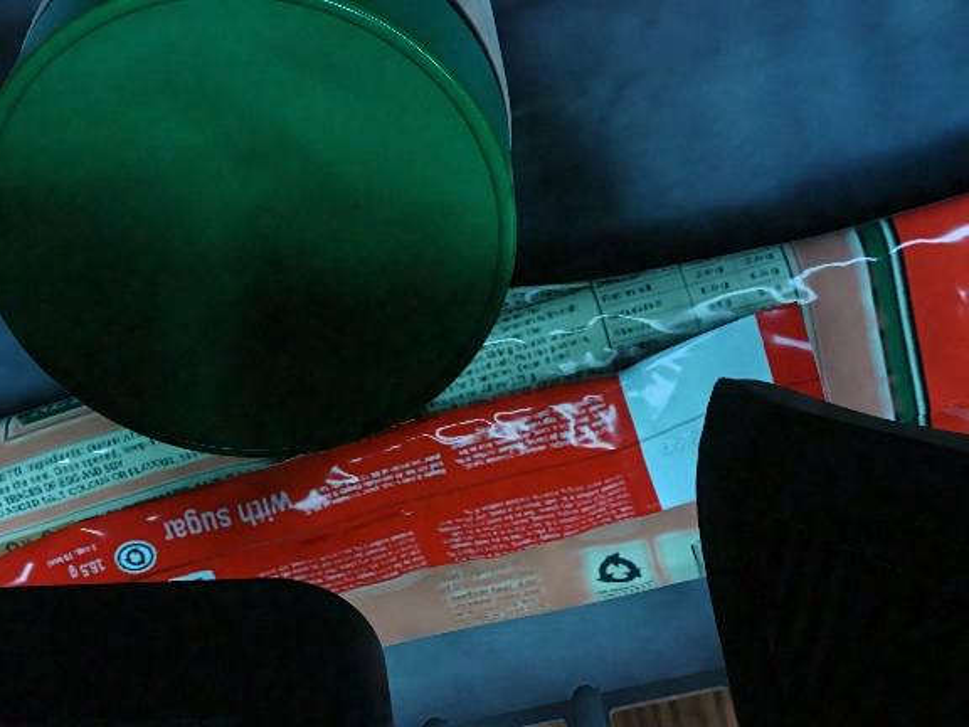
Relative to my fingertips, how far to the side is the spot at (x=737, y=330)? A rough figure will do. Spell it out.
Answer:
three inches to the right
How far would my fingertips travel in a straight line to get to the spot at (x=633, y=265)? A rough figure will do. Spell it out.
Answer:
five inches
What left-right shift would put the TCP in line with the spot at (x=722, y=47)? A rough figure will do. Spell it out.
Answer:
three inches to the right
How far forward, along the gripper's axis, is the spot at (x=722, y=47) from the tips of the jaws? A rough figure will do. Spell it out.
Answer:
four inches
Before grasping, in my camera's picture, do I need to go up or down to point straight at the spot at (x=722, y=47)?
Answer:
up
